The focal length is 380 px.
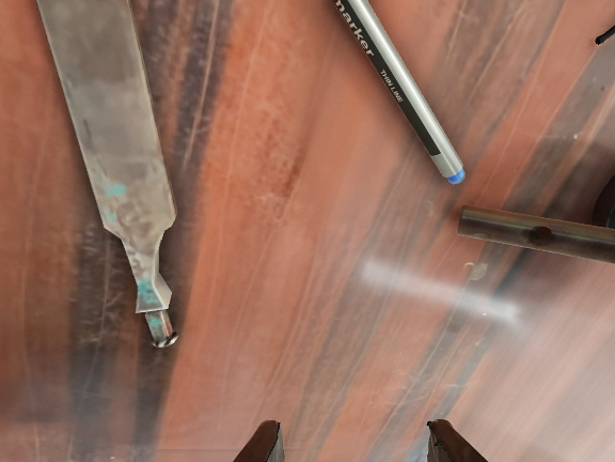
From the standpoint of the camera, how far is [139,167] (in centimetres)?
15.1

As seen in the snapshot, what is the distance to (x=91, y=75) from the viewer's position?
13.6cm

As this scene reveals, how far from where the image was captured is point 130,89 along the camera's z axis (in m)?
0.139

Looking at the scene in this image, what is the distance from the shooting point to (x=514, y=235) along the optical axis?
0.166 meters

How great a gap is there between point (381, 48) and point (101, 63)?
96 millimetres

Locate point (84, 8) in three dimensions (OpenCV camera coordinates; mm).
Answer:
(-69, -70, 127)

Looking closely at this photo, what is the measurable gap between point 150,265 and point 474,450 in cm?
13.6

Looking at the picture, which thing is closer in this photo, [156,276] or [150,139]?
[150,139]

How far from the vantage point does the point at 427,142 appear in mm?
158

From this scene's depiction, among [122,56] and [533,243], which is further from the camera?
[533,243]

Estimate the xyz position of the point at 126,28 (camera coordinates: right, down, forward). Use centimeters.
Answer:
(-5.9, -6.6, 13.1)

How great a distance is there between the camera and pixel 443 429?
93mm

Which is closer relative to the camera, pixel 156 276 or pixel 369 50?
pixel 369 50

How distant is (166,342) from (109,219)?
0.061 m

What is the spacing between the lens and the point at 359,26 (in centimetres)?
13.3

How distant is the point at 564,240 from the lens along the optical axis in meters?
0.157

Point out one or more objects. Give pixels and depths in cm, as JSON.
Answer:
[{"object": "grey metal chisel", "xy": [131, 180], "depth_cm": 15.1}, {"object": "blue marker pen", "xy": [388, 64], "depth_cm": 14.0}]

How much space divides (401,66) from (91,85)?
0.359 feet
